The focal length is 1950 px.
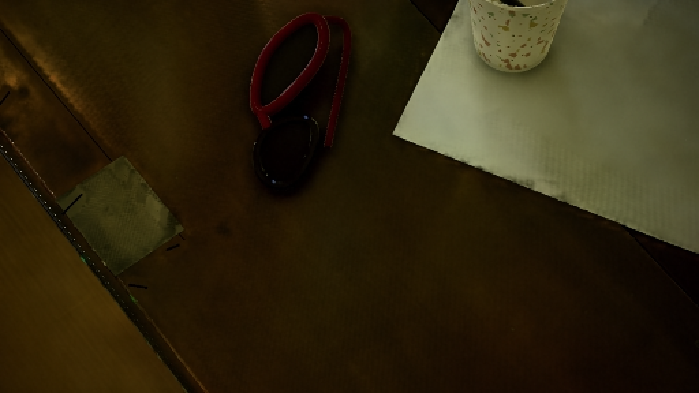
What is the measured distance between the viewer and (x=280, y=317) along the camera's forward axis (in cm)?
140.3

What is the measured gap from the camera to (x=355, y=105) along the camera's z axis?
4.867 feet

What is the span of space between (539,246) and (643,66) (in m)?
0.177

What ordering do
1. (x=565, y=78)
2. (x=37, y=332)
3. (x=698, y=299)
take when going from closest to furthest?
(x=698, y=299)
(x=565, y=78)
(x=37, y=332)

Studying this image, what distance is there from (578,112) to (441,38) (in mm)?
122

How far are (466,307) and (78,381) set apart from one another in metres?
0.960

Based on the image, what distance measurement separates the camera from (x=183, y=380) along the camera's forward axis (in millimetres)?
1392

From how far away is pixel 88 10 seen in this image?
60.43 inches

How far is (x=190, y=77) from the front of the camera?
1.502 metres

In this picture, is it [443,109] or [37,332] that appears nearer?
[443,109]

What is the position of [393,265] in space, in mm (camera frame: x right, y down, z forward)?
(32, 50, 1419)

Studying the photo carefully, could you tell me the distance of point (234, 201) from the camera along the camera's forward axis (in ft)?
4.754

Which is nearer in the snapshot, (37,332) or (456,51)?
(456,51)

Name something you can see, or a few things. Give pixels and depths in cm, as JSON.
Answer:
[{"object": "sunglasses", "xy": [284, 156], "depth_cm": 145.7}]

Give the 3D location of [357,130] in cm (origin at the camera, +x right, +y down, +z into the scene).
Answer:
(0.6, -5.0, 147.3)

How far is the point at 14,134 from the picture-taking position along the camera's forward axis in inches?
58.44

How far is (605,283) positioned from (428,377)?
14.7cm

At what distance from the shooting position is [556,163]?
4.762 feet
